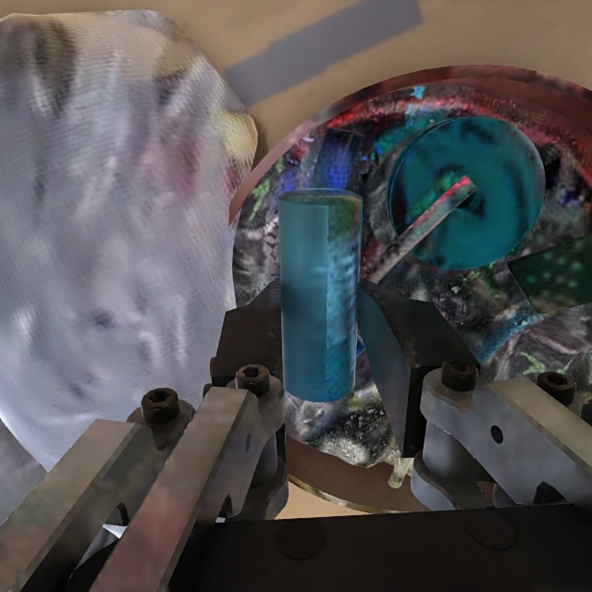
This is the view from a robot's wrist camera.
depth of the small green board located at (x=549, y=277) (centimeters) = 14
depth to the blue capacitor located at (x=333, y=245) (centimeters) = 12
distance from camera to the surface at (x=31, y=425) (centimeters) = 12
